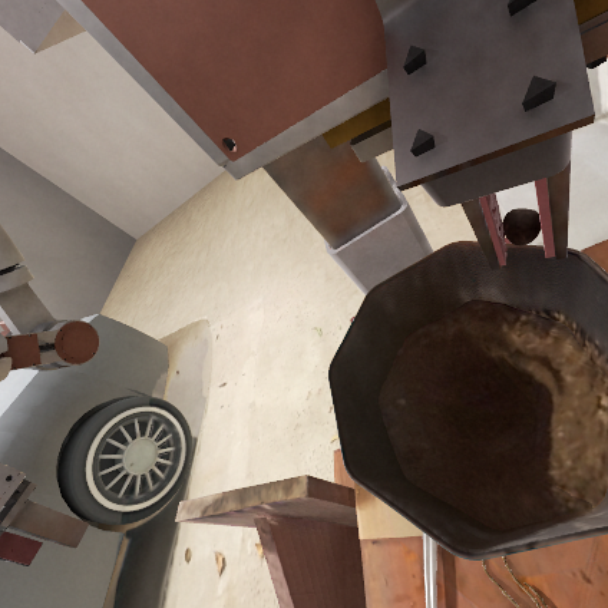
Say which is more distant from the camera: the dark octagonal pot near (542, 438) or the surface at (228, 505).
Answer:
the surface at (228, 505)
Measure how far the surface at (231, 131) and the dark octagonal pot near (542, 438) are from each other.
Answer:
26.0 centimetres
Which of the surface at (481, 284) and the surface at (231, 131) is at the front, depth-wise?
Answer:
the surface at (231, 131)
What depth does the camera see the surface at (349, 2) at?
Answer:
6.2 centimetres
How far does the camera sit from the surface at (537, 266)?
Answer:
19.2 centimetres
